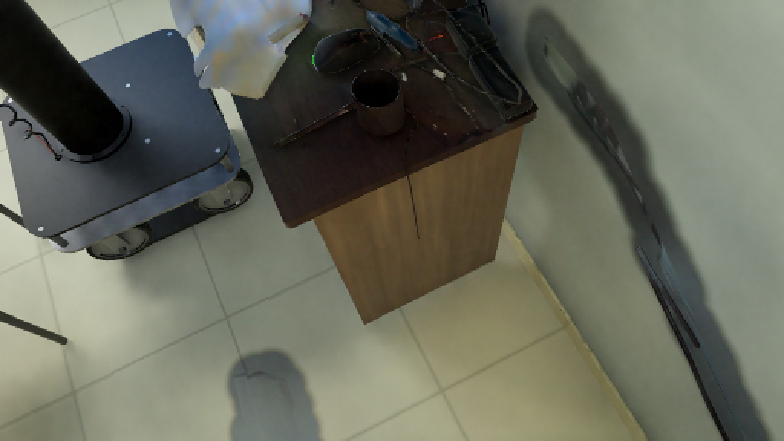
Q1. Hey, how wide's the black computer mouse at pixel <345, 43>?
1: 33 millimeters
2: 60 millimeters
A1. 2: 60 millimeters

Q2. Measure longest side of the dark cylindrical container at pixel <383, 89>.
1: 326 millimeters
2: 108 millimeters
3: 567 millimeters
4: 187 millimeters
A2. 2: 108 millimeters

Q3. Can u tell how long the black computer mouse at pixel <345, 43> is
1: 37 millimeters
2: 67 millimeters
3: 121 millimeters
4: 217 millimeters
A3. 3: 121 millimeters

Q4. Estimate the dark cylindrical container at pixel <383, 89>'s real width, not how big it looks in the image.
1: 31 millimeters
2: 48 millimeters
3: 114 millimeters
4: 74 millimeters
A4. 4: 74 millimeters

